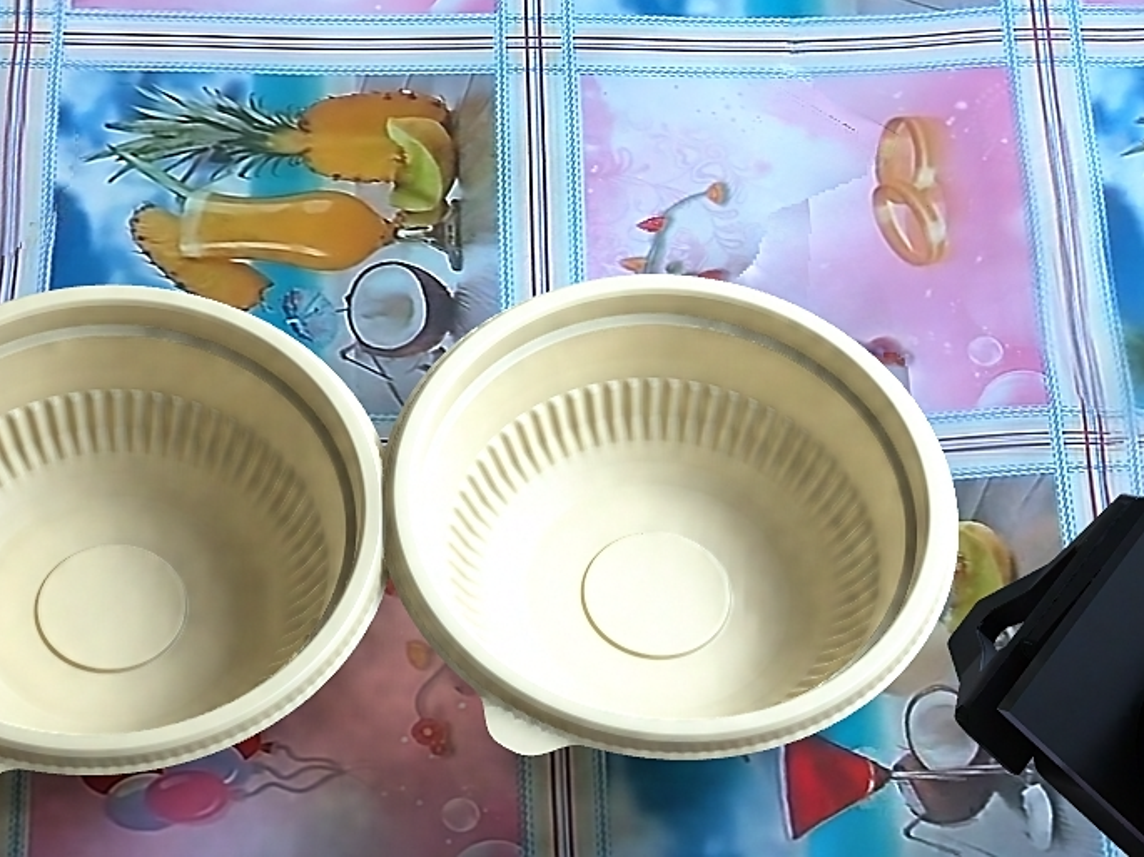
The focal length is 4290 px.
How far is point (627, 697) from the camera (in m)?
1.141
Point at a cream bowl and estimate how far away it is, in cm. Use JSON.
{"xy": [815, 476], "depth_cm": 117.1}
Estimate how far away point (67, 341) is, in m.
1.158
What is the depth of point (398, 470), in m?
1.121
